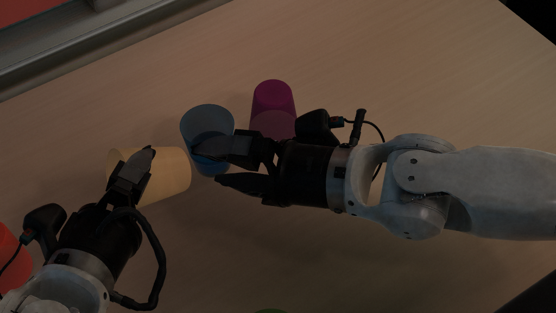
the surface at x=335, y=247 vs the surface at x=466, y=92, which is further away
The surface at x=466, y=92
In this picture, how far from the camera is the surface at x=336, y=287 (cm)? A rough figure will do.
About 107 centimeters
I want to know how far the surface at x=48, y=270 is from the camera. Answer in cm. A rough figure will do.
About 81 centimeters
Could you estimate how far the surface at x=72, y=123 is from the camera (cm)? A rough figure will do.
About 126 centimeters
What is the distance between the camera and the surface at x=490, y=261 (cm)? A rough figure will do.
About 110 centimeters
